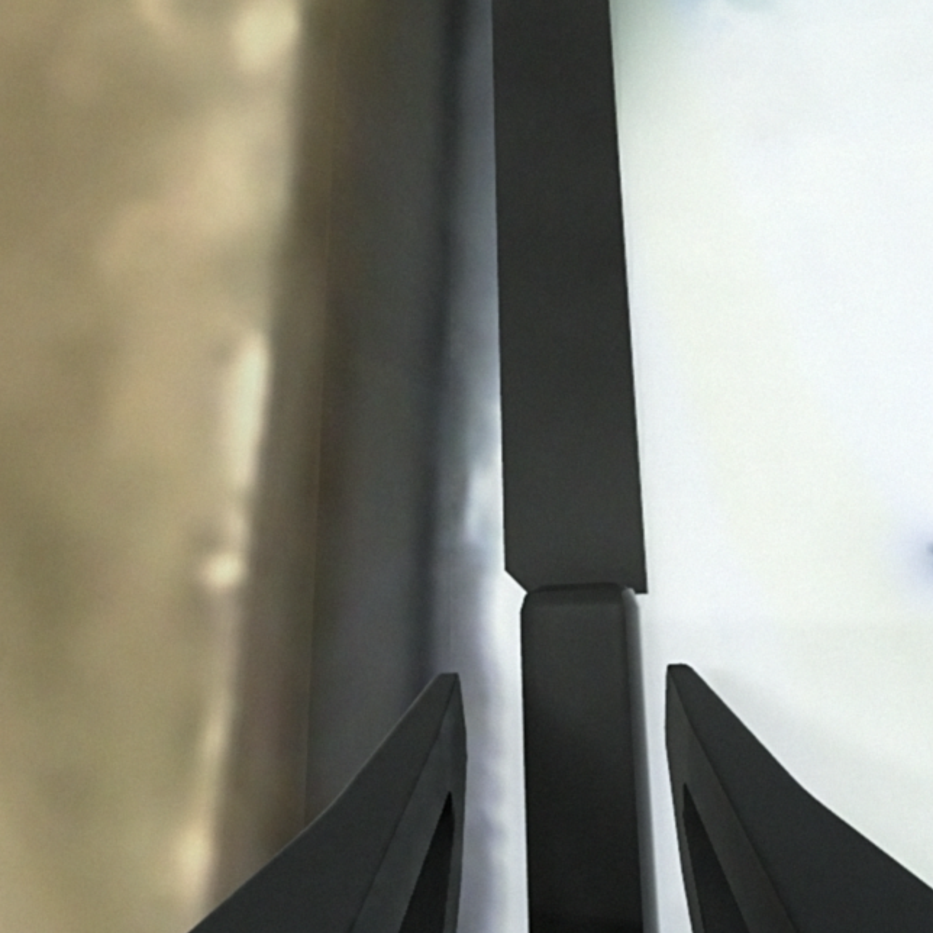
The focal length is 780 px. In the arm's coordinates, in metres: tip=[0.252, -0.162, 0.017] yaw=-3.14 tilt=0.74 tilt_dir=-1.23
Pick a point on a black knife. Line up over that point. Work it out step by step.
Black knife: at (542, 235)
Spot straight below the gripper: (578, 697)
Gap right in the picture ≈ -0.005 m
Gap up in the picture ≈ 0.079 m
Picture right, in the arm's axes = (cos(yaw), sin(yaw)) = (cos(-3.14), sin(-3.14)) = (-1.000, -0.002)
Picture up, in the arm's axes = (-sin(yaw), cos(yaw)) = (0.002, -1.000)
Move = gap right · picture right + gap up · picture up = -0.005 · (-1.000, -0.002) + 0.079 · (0.002, -1.000) = (0.005, -0.079) m
Goal = tip + move = (0.252, -0.162) + (0.005, -0.079) = (0.257, -0.241) m
Length of the move = √(0.005² + (-0.079)²) = 0.079 m
Lined up before the move (within 0.02 m)? 0.079 ≥ 0.02, so no
